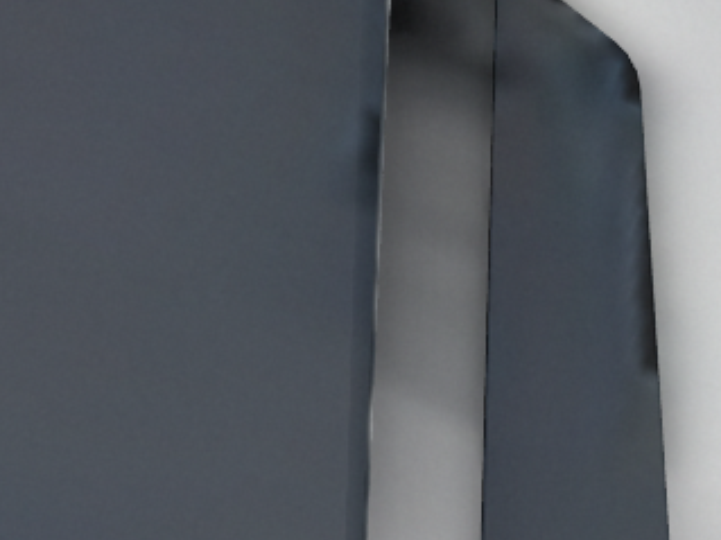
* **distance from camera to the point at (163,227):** 63.9 cm
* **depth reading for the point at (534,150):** 67.4 cm
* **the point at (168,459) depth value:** 62.9 cm
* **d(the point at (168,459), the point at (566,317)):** 6.7 cm
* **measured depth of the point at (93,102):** 64.5 cm
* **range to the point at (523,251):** 66.9 cm
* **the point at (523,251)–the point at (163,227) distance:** 5.7 cm
